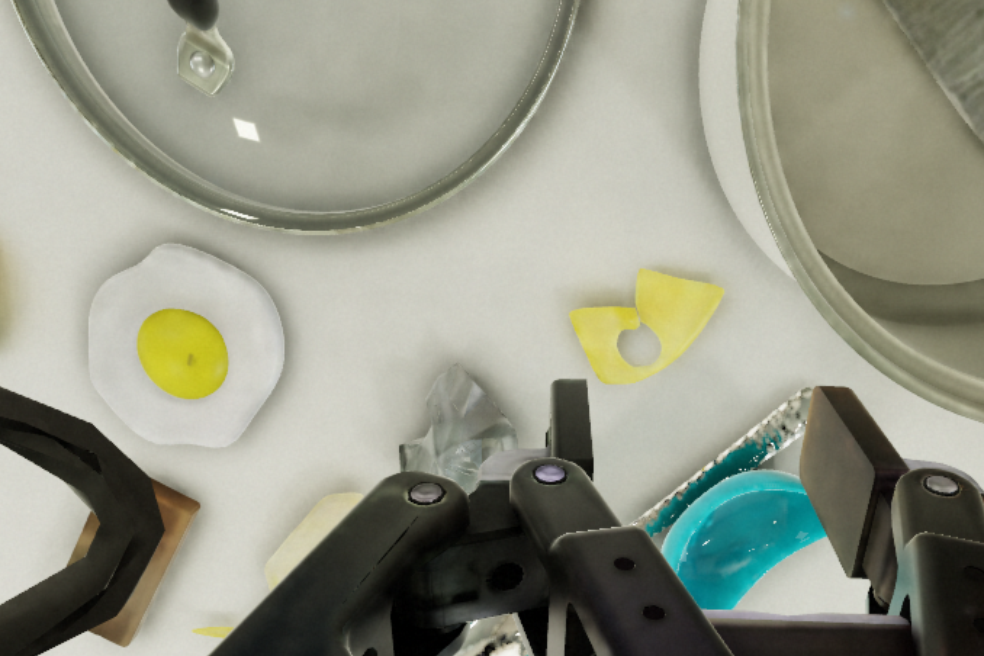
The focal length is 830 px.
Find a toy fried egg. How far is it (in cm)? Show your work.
Pixel: (158, 347)
Opposite edges: (98, 291), (263, 401)
Size in pixels = sqrt((263 - 98)**2 + (401 - 291)**2) = 198 px
Physical size ~ 6.3 cm
Distance = focal length * physical size / size in pixels = 830 * 6.3 / 198 = 26.4 cm
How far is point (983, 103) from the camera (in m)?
0.252
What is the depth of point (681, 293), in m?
0.276
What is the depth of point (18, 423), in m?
0.078
